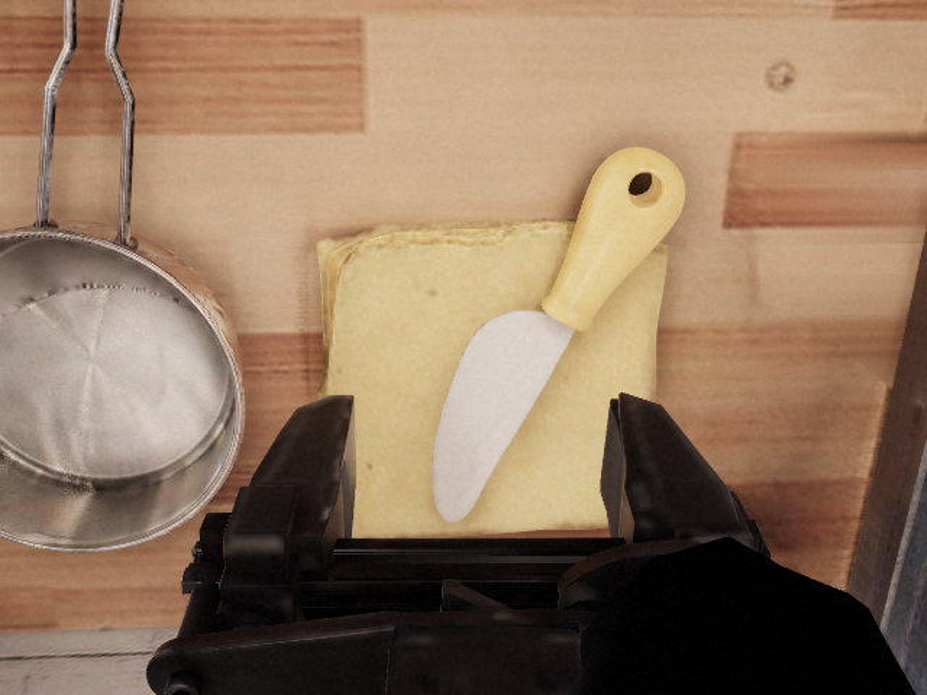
How far off are the gripper fingertips from the knife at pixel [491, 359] in inches?
approx. 3.4 inches
how far left-right is the silver metal pot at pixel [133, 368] relative to the hand
I need it in inches.
4.2 inches to the left
So is the spot at pixel [568, 427] left of the fingers, or right of them?
right
Which way is the spot at pixel [341, 238] from the fingertips, left or right, and how far in inches?
1.6 inches to the left
left/right distance from the fingertips to the spot at pixel [60, 362]
I need it in inches.
5.0 inches to the left
how far ahead of the gripper tips is the silver metal pot along its axis
I need it in inches.
approx. 3.3 inches
Would the spot at pixel [568, 427] remain out ahead of the end effector after it moves 5 inches forward?
no
Tell me the along-axis distance from the gripper's tips to the spot at pixel [341, 238]. I need it in inches.
approx. 3.6 inches
